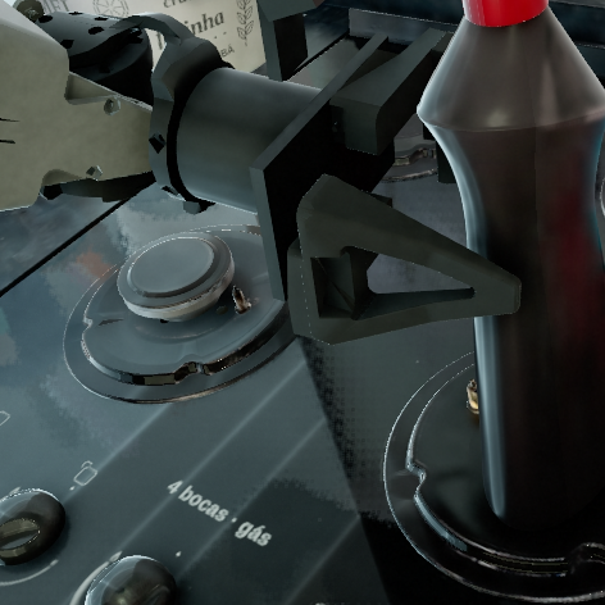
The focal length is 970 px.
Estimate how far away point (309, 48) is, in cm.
83.9
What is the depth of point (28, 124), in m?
0.37
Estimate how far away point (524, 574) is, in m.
0.41
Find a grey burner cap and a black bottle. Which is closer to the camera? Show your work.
Grey burner cap: at (176, 274), depth ≈ 56.7 cm
Black bottle: at (508, 59), depth ≈ 30.1 cm
Comparison: 30.1 < 56.7
Answer: black bottle
